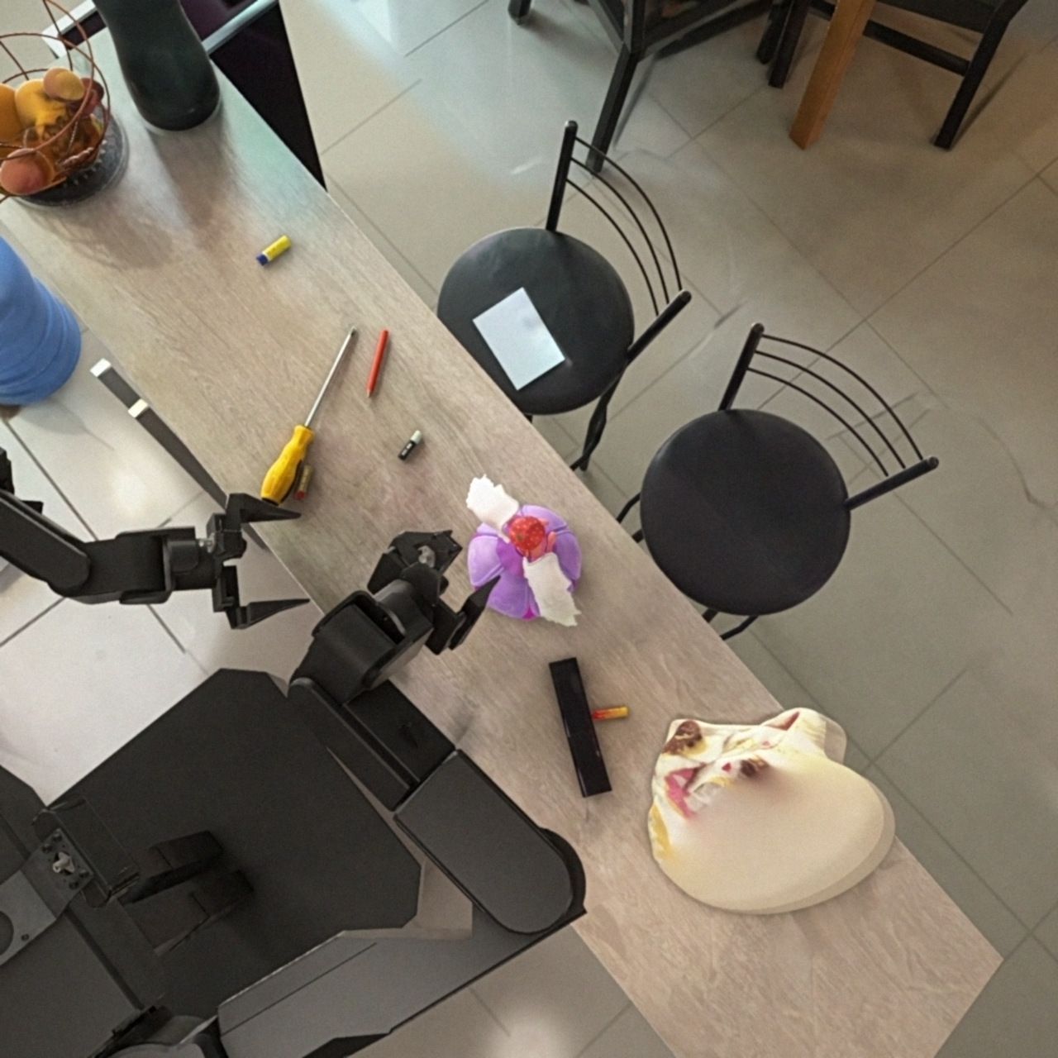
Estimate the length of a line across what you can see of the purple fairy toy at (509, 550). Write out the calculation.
True size ≈ 13.6 cm
Opposite edges: (468, 551), (580, 549)
Apparent size = sqrt((580 - 468)^2 + (551 - 549)^2) = 112 px
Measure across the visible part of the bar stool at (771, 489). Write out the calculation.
True size ≈ 32.2 cm
Opposite edges: (696, 417), (842, 557)
Apparent size = sqrt((842 - 696)^2 + (557 - 417)^2) = 202 px
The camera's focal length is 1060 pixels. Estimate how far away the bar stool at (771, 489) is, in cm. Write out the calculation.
Distance = focal length * true size / apparent size = 1060 * 32.2 / 202 = 169.0 cm
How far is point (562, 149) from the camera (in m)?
1.63
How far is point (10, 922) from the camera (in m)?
0.89
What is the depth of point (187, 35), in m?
1.35
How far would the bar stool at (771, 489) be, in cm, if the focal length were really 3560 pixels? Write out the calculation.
Distance = focal length * true size / apparent size = 3560 * 32.2 / 202 = 567.5 cm
